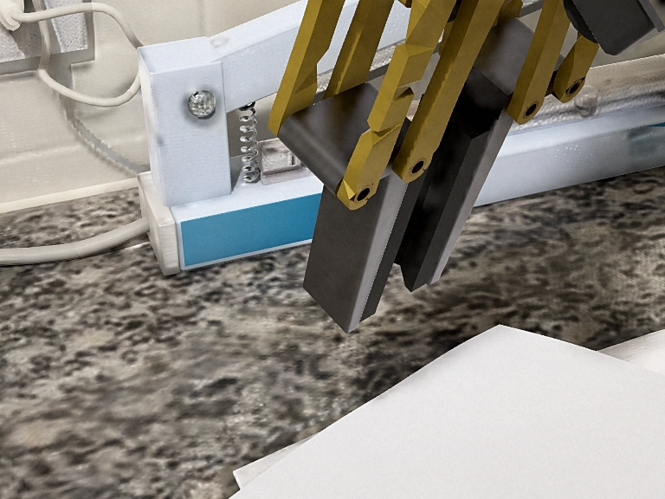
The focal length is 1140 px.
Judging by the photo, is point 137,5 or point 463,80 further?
point 137,5

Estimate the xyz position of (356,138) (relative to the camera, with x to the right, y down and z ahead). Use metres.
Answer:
(0.006, -0.027, 0.278)

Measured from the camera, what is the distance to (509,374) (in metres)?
0.43

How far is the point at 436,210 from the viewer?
33.1cm

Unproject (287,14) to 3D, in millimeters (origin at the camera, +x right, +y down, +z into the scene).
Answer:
(-20, -101, 493)

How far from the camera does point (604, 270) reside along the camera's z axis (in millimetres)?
517

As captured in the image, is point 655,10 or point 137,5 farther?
point 137,5

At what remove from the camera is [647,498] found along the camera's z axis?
382 mm

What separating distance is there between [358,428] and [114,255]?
17.3cm

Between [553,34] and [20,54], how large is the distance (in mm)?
302

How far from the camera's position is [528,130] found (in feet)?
1.85

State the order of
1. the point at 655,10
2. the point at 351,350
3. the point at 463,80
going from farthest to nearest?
the point at 351,350 → the point at 463,80 → the point at 655,10

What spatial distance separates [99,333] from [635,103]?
0.954 feet

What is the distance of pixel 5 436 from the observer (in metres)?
0.43

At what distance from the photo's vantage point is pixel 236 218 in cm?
51.1

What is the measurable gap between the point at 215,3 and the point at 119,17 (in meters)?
0.07

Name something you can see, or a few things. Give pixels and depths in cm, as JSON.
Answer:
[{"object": "white power cord", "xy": [23, 253], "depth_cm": 51.8}]

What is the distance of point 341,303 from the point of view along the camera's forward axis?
0.34 metres
